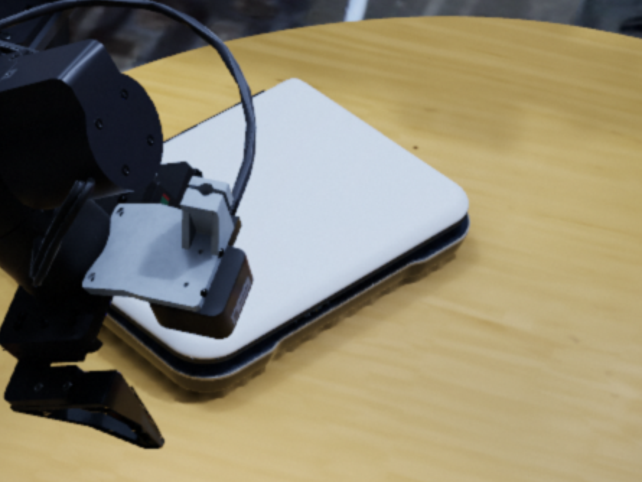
1. What's the range from the camera to the spot at pixel <349, 15>? Answer in a sentence.
Along the camera's viewing axis, the spot at pixel <349, 15> is 3.01 metres out.
2. i need the depth for the spot at pixel <590, 429>
Answer in a sentence.
From the viewpoint of this photo, the spot at pixel <590, 429> is 1.72 metres away.
3. Which object lies further away from the lens, the spot at pixel <130, 129> or the spot at pixel <303, 183>? Answer in a sentence.
Ranking the spot at pixel <130, 129> and the spot at pixel <303, 183> by depth, the farther comes out as the spot at pixel <303, 183>.
4. In three-dimensional space, how far apart are the spot at pixel <284, 248> and the spot at pixel <349, 15>? Answer in a sentence.
The 3D distance between the spot at pixel <284, 248> and the spot at pixel <349, 15> comes to 1.27 metres.
